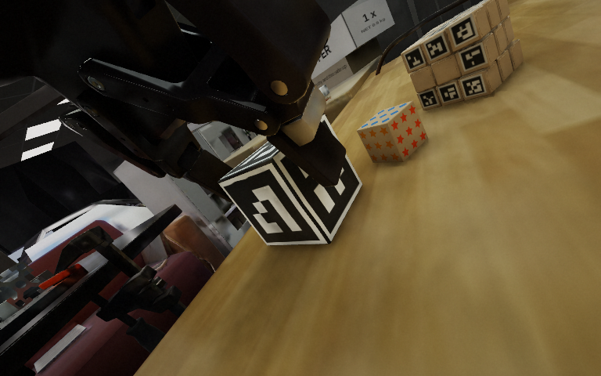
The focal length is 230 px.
- depth to the puzzle cube seen at x=484, y=45 (cm): 15.9
- depth reading for point x=546, y=121 (cm): 11.5
- point x=42, y=372 distance from viewpoint (cm): 101.8
- less depth (point x=559, y=115 vs point x=386, y=372): point x=386, y=372
- point x=577, y=271 camera range (cm): 6.1
